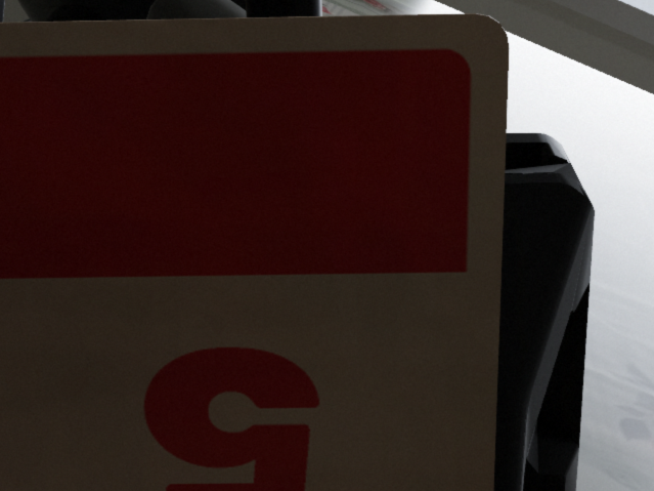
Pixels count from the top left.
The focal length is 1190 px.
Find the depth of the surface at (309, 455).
About 12.2 centimetres
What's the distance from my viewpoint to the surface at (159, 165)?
About 11.1 centimetres
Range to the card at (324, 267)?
About 11.4 centimetres
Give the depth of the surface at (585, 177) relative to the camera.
About 93.1 centimetres
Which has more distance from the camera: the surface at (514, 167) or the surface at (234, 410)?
The surface at (514, 167)
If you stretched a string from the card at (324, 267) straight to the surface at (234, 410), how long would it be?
About 1.8 centimetres
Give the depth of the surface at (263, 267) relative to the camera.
About 11.4 centimetres
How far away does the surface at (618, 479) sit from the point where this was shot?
About 45.8 centimetres
